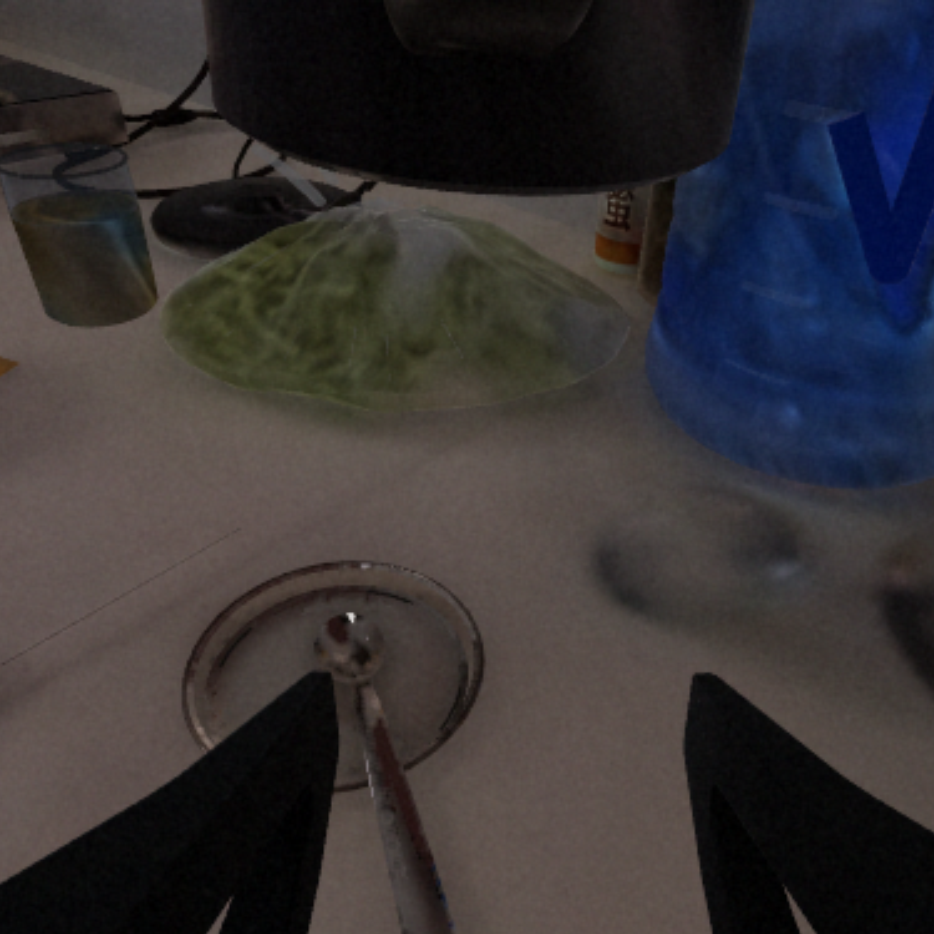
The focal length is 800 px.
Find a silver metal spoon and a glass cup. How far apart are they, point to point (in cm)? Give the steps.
Silver metal spoon: at (434, 925), depth ≈ 19.5 cm
Glass cup: at (85, 240), depth ≈ 44.8 cm
Difference in the image plane ≈ 33.1 cm
Depth difference = 44.8 - 19.5 = 25.3 cm
Total distance = √(difference in the image plane² + depth difference²) = √(33.1² + 25.3²) = 41.7 cm
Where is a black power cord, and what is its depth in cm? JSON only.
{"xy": [185, 95], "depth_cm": 77.9}
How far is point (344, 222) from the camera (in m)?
0.450
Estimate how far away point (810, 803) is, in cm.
7.3
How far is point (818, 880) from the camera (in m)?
0.069
